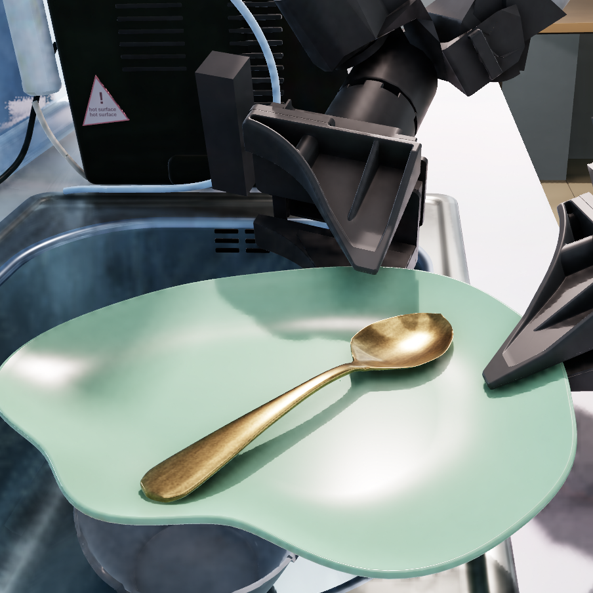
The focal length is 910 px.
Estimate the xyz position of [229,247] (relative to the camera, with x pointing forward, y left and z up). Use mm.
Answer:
(827, 61, 45)

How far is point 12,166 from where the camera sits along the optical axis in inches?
37.15

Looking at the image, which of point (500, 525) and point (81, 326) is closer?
point (500, 525)

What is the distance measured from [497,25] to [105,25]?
43.5 centimetres

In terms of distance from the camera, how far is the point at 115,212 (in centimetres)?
84.8

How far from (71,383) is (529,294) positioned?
0.38m

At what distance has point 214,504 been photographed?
314 mm

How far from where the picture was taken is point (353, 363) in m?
0.39

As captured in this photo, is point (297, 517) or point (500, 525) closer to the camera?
point (500, 525)

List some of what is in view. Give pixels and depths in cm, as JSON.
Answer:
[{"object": "hose", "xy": [275, 81], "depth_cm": 74.2}, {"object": "spoon", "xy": [427, 345], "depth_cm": 42.3}]

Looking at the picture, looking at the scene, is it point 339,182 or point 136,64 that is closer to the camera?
point 339,182

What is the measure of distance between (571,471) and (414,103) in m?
0.24

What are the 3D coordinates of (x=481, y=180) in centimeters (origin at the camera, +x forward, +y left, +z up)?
(89.8, -18.3, 11.5)

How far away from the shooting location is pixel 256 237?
56.3 centimetres

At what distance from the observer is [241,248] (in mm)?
826

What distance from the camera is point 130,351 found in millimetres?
420

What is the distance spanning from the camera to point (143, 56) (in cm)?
85.9

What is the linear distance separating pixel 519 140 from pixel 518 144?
0.02 m
